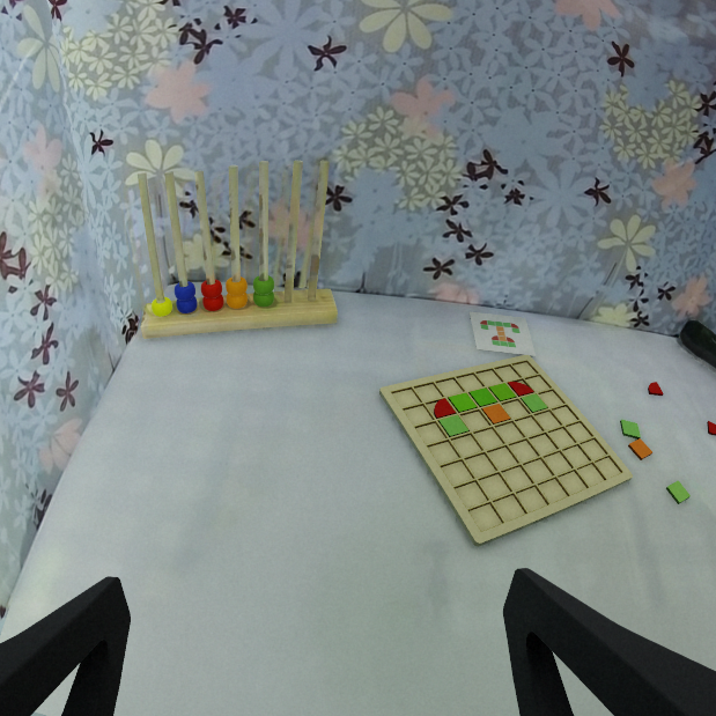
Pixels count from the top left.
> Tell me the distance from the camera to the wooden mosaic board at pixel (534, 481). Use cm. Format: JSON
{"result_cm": 50.0}
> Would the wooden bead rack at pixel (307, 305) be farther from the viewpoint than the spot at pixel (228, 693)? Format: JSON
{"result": true}
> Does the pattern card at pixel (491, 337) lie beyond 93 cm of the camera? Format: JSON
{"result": false}
